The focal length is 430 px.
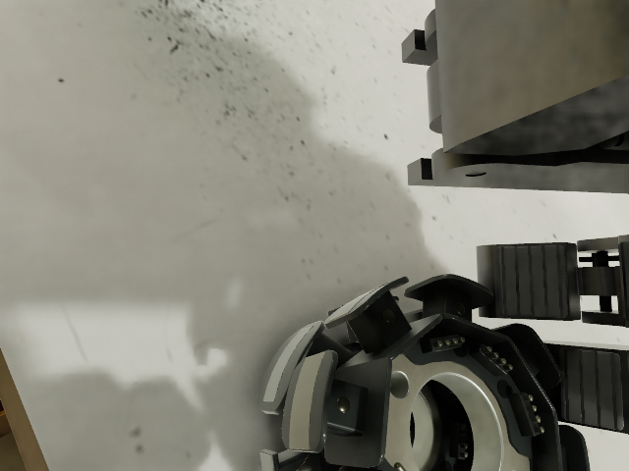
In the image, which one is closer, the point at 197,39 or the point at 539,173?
the point at 539,173

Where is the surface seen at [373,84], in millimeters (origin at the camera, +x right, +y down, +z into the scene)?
(30, -77, 220)

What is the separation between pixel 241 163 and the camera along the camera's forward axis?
0.174 m

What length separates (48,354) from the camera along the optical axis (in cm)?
12.6

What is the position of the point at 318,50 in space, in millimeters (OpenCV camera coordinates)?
(2, -92, 214)

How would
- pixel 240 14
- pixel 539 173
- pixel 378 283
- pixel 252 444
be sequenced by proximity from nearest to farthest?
pixel 539 173 → pixel 252 444 → pixel 378 283 → pixel 240 14

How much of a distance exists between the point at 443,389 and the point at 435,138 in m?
0.130

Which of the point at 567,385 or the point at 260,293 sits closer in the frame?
the point at 567,385

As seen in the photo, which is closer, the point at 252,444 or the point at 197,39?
the point at 252,444

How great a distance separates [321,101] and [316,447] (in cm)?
15.7

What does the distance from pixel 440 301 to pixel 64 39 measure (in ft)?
0.548

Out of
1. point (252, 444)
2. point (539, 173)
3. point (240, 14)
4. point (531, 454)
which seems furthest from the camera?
point (240, 14)

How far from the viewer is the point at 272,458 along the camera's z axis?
118 mm

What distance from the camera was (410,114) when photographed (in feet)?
0.730

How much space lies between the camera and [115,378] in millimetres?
130

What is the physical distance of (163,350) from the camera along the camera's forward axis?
13.8 cm

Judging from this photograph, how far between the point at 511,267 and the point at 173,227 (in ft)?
0.371

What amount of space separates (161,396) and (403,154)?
14.9cm

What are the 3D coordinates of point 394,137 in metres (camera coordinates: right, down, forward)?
(0.040, -0.048, 0.212)

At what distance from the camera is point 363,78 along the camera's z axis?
21.9 cm

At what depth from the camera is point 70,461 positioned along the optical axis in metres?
0.119

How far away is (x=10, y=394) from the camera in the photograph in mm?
119

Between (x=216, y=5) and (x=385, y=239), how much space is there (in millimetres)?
134
